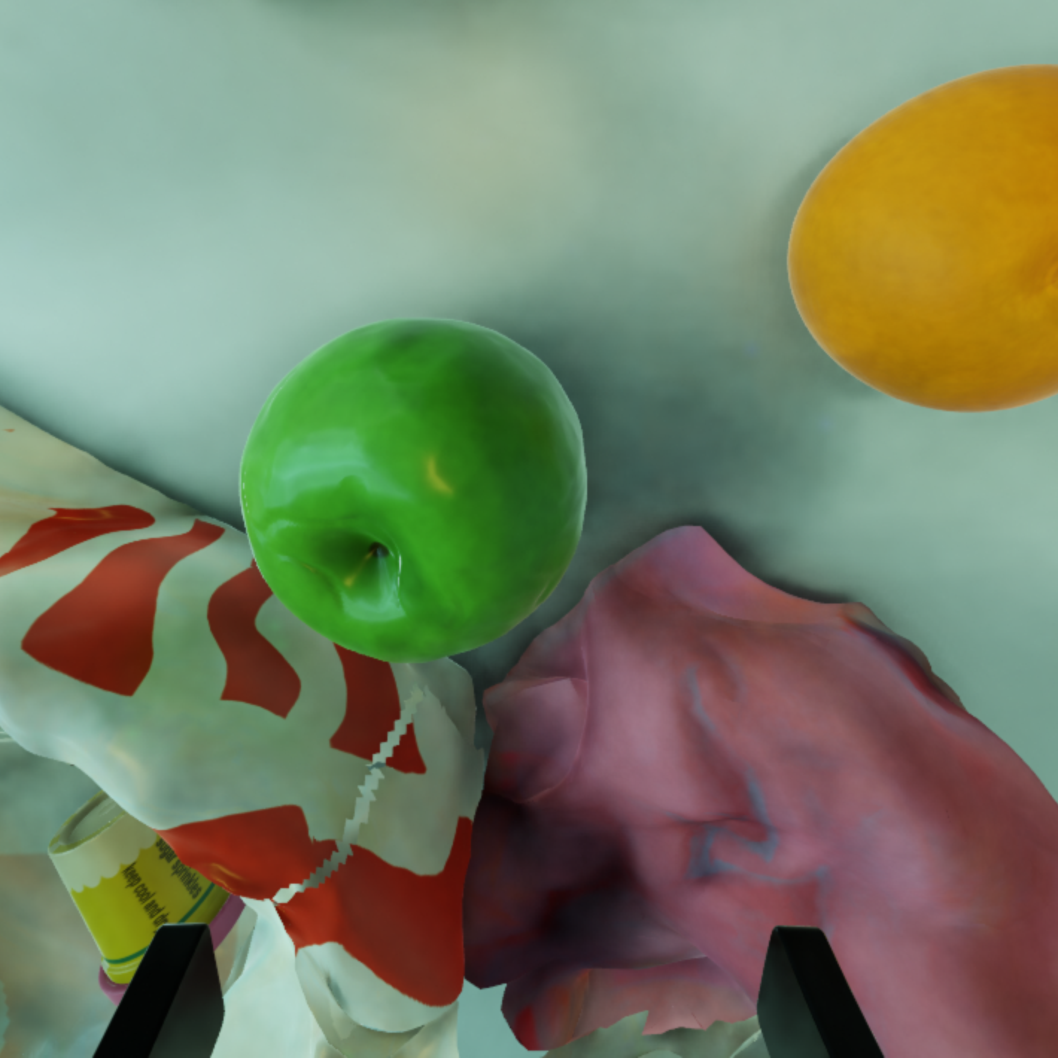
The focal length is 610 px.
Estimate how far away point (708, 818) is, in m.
0.16
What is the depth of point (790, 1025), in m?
0.09
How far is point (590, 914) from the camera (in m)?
0.20
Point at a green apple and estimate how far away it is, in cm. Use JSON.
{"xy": [404, 531], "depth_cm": 11.0}
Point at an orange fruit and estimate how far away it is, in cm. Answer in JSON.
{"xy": [935, 297], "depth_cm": 11.9}
